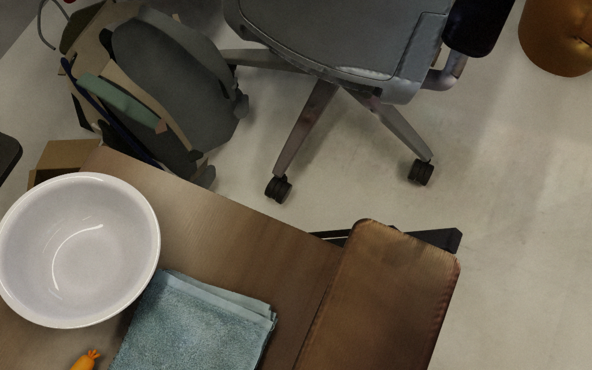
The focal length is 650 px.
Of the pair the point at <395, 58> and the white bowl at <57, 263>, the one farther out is the point at <395, 58>.
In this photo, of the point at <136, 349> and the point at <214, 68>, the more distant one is the point at <214, 68>.
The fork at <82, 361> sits 817 mm from the camera.
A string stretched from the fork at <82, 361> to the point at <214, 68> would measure 908 mm.
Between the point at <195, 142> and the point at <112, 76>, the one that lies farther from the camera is the point at <195, 142>.
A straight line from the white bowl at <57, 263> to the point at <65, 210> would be 73 mm long.
